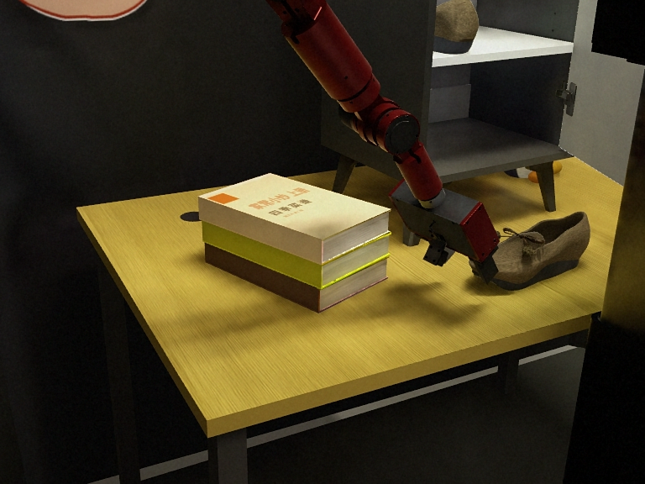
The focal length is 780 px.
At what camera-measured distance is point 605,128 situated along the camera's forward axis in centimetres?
133.5

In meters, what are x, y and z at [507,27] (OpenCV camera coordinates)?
(0.378, -0.438, 1.585)

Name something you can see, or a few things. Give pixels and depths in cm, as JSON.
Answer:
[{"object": "dark book", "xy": [372, 276], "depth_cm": 123.7}, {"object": "yellow green book", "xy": [249, 252], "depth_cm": 122.1}, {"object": "white shelf board", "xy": [490, 39], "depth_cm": 146.7}, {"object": "cream book", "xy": [280, 213], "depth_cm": 119.9}, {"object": "brown slipper", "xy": [566, 238], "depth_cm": 125.4}]

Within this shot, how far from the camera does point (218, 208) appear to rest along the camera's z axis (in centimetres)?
123.6

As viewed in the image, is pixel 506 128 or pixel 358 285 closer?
pixel 358 285

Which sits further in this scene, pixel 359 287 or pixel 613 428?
pixel 359 287

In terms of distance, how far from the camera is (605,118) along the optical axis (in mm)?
1333

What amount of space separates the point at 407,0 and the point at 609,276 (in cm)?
54.4

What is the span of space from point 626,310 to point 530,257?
238 mm

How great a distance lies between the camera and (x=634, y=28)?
0.841m

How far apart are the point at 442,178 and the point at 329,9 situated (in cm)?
50.5

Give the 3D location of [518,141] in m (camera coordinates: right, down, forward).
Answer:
(0.393, -0.201, 1.556)

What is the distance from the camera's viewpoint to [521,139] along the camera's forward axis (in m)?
1.574

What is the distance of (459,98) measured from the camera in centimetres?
170.4

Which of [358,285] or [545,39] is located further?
[545,39]

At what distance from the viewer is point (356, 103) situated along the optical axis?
3.227 ft

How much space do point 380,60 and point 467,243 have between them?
1.398 feet

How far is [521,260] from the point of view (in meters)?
1.213
